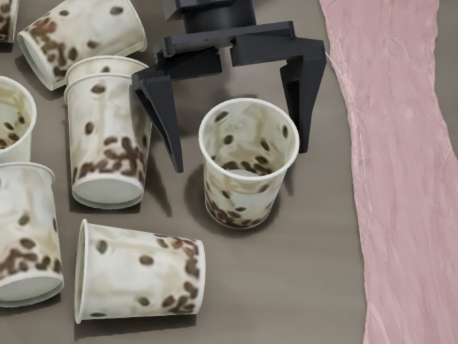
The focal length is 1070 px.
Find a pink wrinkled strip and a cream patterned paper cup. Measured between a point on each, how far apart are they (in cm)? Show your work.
Pink wrinkled strip: at (434, 297), depth ~ 86.3 cm
Cream patterned paper cup: at (236, 182), depth ~ 81.9 cm
Difference in the image plane ~ 18.4 cm
Depth difference = 86.3 - 81.9 = 4.4 cm
Total distance = sqrt(difference in the image plane**2 + depth difference**2) = sqrt(18.4**2 + 4.4**2) = 18.9 cm
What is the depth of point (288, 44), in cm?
82.6
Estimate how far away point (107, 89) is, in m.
0.86
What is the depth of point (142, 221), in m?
0.88
